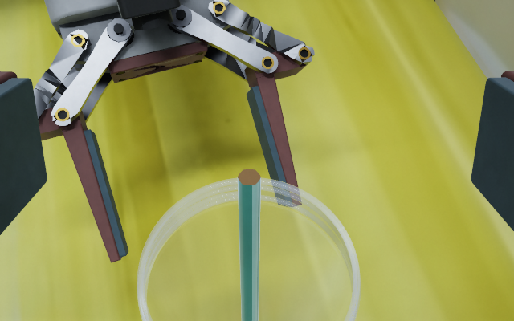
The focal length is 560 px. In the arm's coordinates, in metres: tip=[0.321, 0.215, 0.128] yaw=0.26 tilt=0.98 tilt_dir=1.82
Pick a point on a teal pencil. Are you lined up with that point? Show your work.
Teal pencil: pixel (247, 257)
Going straight down, the gripper lands: below the picture
Error right in the picture ≈ -0.004 m
Error up in the picture ≈ 0.015 m
Picture right, in the arm's axes = (cos(yaw), sin(yaw)) = (cos(0.26), sin(0.26)) = (0.966, 0.257)
Picture up, in the arm's axes = (-sin(yaw), cos(yaw)) = (-0.257, 0.966)
Move = error right × picture right + error up × picture up = -0.004 × (0.966, 0.257) + 0.015 × (-0.257, 0.966) = (-0.008, 0.013) m
Goal = tip + move = (0.321, 0.215) + (-0.008, 0.013) = (0.313, 0.228) m
Length of the move = √((-0.008)² + 0.013²) = 0.015 m
Lined up (within 0.02 m)? 0.015 < 0.02, so yes
